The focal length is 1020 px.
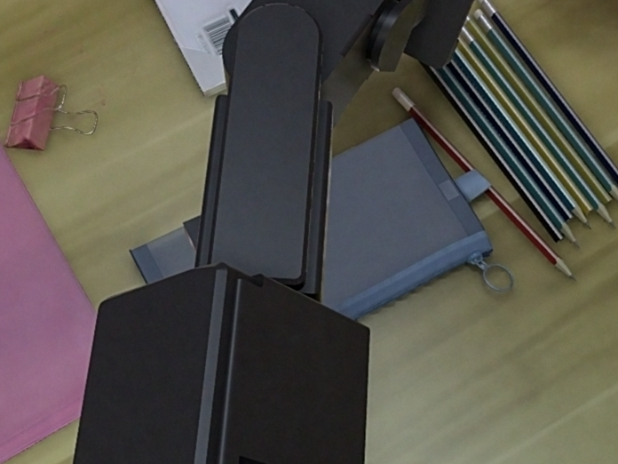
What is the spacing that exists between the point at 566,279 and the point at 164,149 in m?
0.30

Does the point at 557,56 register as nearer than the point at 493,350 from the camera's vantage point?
No

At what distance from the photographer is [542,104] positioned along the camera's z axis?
730 millimetres

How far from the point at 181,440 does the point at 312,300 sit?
0.294 feet

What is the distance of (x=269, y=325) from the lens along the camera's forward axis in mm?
414

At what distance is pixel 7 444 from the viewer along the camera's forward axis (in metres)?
0.66

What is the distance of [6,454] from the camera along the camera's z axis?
0.66 m

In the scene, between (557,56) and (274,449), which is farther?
(557,56)

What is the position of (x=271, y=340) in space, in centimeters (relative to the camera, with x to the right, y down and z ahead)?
(-1.5, 4.4, 41.2)

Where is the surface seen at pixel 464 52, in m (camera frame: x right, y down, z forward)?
(0.114, -0.132, 0.746)

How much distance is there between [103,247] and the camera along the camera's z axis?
71.1 cm

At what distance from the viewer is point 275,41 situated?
49.4 cm

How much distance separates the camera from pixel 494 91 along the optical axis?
734 millimetres

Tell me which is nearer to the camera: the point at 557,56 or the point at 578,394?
the point at 578,394

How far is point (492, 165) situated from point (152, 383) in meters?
0.38

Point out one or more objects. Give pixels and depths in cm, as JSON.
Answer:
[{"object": "red pencil", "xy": [557, 259], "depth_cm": 68.7}, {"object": "pink binder clip", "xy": [35, 100], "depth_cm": 73.4}, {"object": "dark striped pencil", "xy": [497, 127], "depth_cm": 72.4}, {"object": "green striped pencil", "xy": [601, 178], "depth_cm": 70.7}, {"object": "blue pen pouch", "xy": [378, 248], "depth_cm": 69.4}]

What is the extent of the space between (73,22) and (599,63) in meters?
0.39

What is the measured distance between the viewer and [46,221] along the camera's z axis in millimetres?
718
